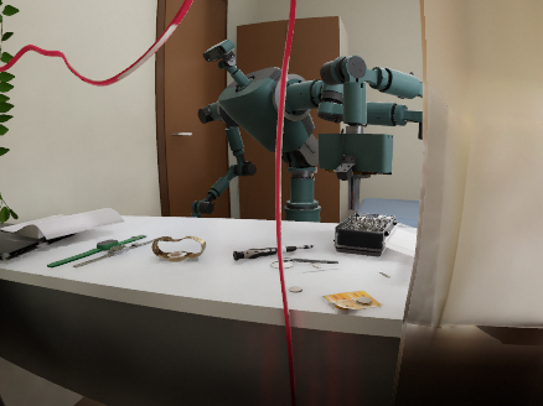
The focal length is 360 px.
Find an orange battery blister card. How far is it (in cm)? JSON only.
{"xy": [350, 298], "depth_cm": 48.1}
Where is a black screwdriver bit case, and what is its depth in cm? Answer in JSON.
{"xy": [370, 238], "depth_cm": 64.9}
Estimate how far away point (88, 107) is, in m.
1.275
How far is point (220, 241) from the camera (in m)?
0.766
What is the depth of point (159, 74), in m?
1.692
